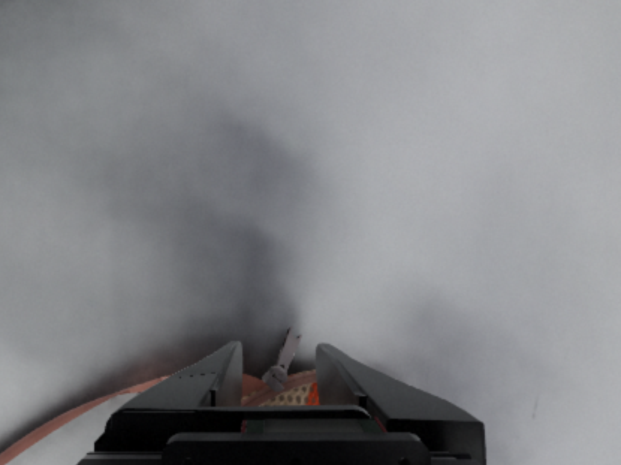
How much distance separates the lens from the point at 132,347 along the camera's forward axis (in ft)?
0.48

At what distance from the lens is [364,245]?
0.652 ft

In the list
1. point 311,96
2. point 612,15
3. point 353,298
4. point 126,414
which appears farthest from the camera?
point 612,15

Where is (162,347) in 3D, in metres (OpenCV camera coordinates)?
(-0.064, 0.049, 0.154)

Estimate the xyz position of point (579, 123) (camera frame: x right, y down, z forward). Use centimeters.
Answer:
(18.1, -7.6, 27.4)

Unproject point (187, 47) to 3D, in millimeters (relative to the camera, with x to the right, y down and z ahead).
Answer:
(-50, -75, 139)

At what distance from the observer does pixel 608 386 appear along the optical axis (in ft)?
1.13

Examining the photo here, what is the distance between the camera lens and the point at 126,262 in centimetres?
14.1

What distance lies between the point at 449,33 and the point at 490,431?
256 mm

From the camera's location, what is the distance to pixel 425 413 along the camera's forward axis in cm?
9.4

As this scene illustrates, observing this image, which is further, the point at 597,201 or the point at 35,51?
the point at 597,201

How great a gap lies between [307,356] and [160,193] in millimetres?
109

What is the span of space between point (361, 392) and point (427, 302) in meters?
0.13

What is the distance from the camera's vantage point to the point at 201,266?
157 millimetres

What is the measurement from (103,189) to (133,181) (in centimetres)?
1.1

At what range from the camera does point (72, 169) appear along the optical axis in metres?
0.13

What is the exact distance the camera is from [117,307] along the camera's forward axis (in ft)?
0.47

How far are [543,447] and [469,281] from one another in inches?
6.54

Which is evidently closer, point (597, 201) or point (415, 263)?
point (415, 263)

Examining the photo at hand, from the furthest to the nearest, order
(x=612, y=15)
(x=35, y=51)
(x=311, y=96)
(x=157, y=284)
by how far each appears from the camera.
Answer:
(x=612, y=15)
(x=311, y=96)
(x=157, y=284)
(x=35, y=51)

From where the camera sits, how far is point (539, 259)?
0.27 metres

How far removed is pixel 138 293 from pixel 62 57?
0.09m

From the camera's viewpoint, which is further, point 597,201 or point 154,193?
point 597,201
